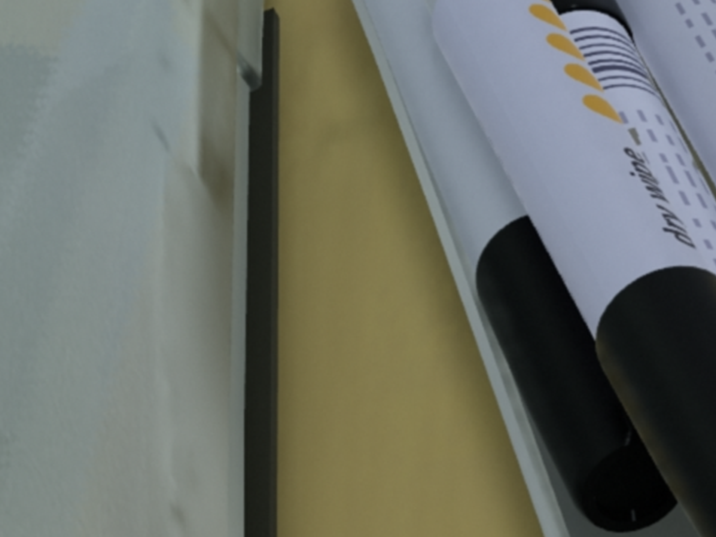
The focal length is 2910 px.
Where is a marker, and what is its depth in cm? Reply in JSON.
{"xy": [554, 106], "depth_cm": 37.7}
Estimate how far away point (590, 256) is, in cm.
35.6
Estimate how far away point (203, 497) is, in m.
0.36
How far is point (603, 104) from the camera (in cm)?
37.9
